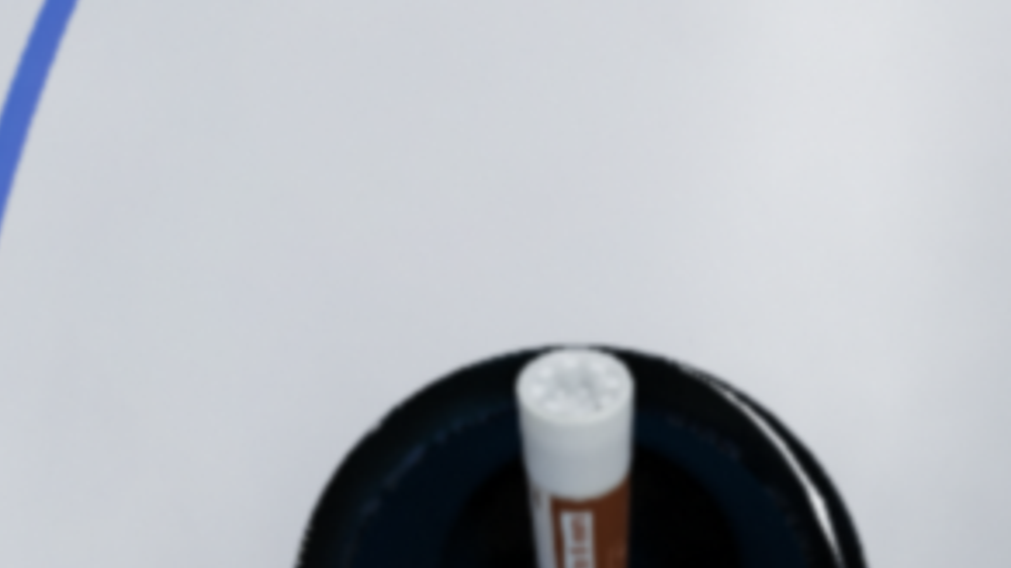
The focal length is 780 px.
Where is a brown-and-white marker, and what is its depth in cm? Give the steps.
Position in the image: (583, 389)
Edge pixels: (534, 524), (625, 524)
Size in pixels = 625 - 534 = 91 px
Real size ~ 1.6 cm
Distance from the camera = focal length * real size / size in pixels = 780 * 1.6 / 91 = 13.7 cm
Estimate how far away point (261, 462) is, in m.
0.221
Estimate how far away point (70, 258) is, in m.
0.235
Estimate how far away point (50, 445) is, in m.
0.222
